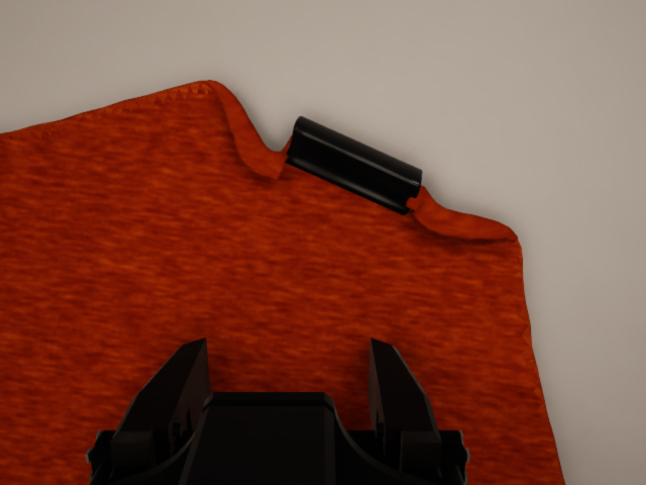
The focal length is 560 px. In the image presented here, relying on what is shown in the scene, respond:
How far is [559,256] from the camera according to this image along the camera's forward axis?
0.205 m

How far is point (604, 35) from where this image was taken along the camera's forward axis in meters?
0.206

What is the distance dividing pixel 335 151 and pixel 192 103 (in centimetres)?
5.6

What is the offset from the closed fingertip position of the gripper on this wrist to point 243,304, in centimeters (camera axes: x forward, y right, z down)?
(0.5, -1.7, -2.2)

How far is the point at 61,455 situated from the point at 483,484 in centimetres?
15.2

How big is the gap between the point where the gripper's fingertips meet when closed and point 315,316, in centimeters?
2.0

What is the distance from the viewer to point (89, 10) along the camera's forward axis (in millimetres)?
208

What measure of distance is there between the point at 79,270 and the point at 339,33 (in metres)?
0.128

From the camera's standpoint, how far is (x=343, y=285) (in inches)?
7.95

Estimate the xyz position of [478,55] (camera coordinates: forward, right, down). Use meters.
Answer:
(0.206, 0.057, -0.069)

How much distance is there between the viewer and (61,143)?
0.668 feet

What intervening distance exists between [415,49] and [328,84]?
1.36 inches

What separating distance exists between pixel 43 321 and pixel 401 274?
13.0 centimetres

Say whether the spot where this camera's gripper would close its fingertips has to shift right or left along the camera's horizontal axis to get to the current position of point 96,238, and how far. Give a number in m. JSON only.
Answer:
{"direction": "left", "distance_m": 0.070}

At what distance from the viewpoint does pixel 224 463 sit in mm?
104

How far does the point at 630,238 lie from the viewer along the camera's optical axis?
205mm

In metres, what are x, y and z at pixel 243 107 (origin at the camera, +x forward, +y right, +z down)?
(0.206, -0.029, -0.050)

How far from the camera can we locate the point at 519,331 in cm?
20.1

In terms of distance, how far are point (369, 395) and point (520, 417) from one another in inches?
2.20

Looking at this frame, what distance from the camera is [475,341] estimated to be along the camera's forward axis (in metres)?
0.201

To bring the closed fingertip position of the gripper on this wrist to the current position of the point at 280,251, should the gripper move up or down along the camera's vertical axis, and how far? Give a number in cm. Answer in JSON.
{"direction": "up", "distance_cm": 4.1}

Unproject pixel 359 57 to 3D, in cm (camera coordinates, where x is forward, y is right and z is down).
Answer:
(20.7, 1.4, -6.8)
